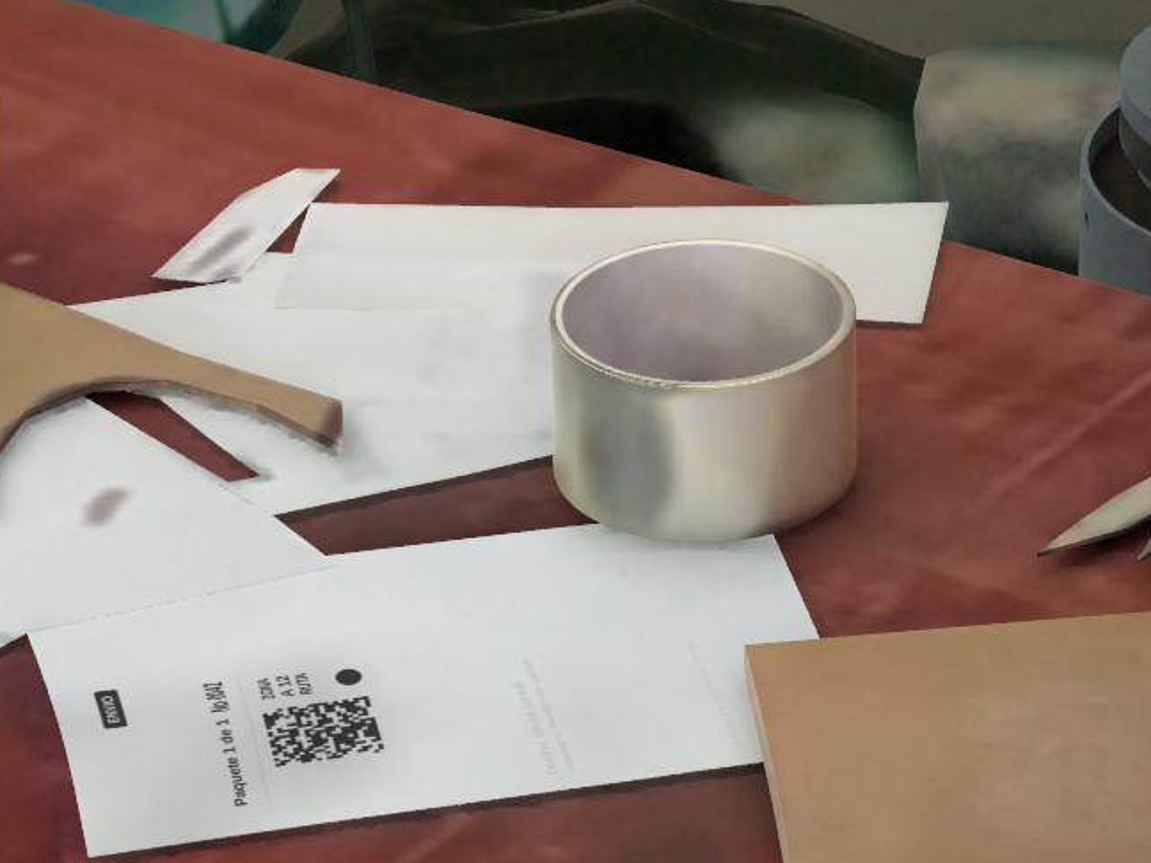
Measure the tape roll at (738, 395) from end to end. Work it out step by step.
Real span ≈ 8.5 cm
Endpoints: (552, 390), (856, 390)
Span in the image = 856 − 552 = 304 px
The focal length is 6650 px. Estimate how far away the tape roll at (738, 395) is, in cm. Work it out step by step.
Depth = focal length × real span ÷ span in the image = 6650 × 8.5 ÷ 304 = 185.9 cm
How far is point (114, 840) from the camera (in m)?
1.738
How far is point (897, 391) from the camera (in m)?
1.937
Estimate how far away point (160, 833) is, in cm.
174.0
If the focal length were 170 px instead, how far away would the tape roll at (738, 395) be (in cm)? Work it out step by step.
Depth = focal length × real span ÷ span in the image = 170 × 8.5 ÷ 304 = 4.8 cm
